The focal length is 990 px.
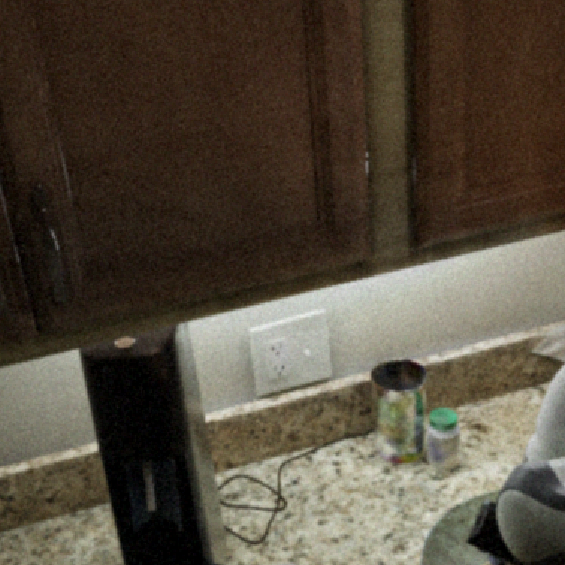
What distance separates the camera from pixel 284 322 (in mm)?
1458

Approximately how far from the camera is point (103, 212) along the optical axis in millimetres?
942

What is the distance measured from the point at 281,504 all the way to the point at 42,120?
787 millimetres

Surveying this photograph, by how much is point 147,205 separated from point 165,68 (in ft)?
0.445

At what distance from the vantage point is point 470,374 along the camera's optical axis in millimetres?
1604

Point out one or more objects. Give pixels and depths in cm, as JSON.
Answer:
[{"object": "multicoloured canister", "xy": [399, 411], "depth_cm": 146.8}]

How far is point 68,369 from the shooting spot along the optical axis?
138.8 cm

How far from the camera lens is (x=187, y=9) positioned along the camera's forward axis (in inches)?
34.51

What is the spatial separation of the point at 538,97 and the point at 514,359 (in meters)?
0.671

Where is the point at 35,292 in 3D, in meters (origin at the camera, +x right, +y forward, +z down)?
(-0.241, 0.955, 0.009)

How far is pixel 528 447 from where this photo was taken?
1025 millimetres

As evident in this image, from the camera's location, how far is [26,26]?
32.80 inches

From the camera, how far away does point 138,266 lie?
0.979 meters

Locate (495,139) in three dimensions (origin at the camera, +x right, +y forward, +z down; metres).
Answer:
(0.222, 1.045, -0.149)

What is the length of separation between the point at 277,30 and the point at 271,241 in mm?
214
